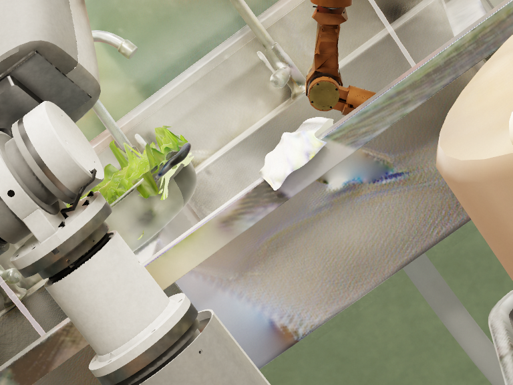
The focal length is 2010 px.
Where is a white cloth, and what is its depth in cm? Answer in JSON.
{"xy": [298, 142], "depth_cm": 265.1}
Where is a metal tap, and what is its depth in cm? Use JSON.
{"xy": [123, 49], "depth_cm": 304.7}
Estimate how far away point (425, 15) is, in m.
3.097
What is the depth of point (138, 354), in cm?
217.8
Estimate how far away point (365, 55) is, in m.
3.115
